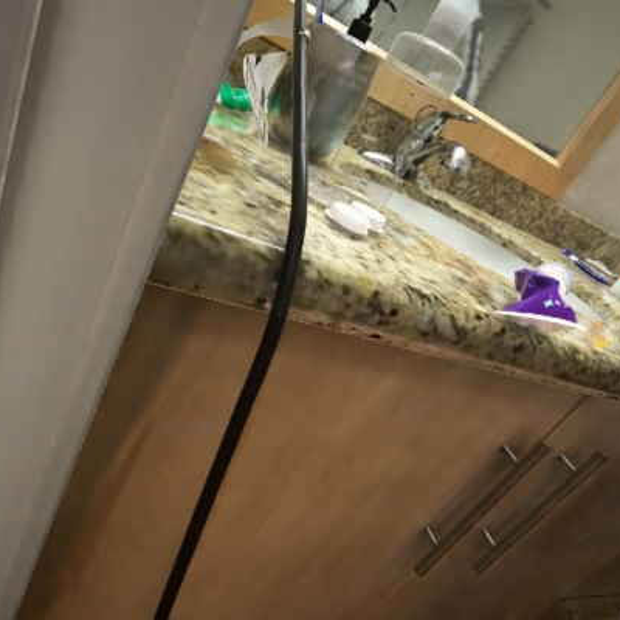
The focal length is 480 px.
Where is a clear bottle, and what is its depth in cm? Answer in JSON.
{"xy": [422, 96], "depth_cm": 34.8}
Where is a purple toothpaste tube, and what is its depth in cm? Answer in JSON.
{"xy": [549, 301], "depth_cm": 29.5}
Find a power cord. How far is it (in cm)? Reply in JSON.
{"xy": [301, 95], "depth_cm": 25.9}
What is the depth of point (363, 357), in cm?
32.9
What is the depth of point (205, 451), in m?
0.341
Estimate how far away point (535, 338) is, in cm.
32.0
